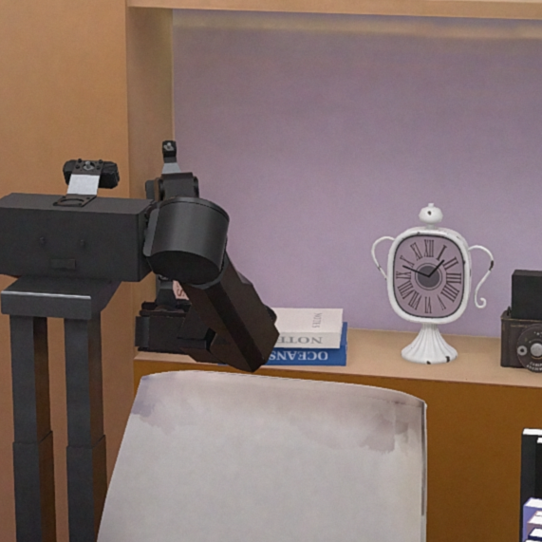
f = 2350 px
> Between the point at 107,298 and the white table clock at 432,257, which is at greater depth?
white table clock at 432,257
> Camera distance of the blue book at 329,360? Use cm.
449
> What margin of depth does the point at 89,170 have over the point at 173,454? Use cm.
65
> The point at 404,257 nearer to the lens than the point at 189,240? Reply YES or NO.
NO
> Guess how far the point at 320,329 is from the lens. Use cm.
448
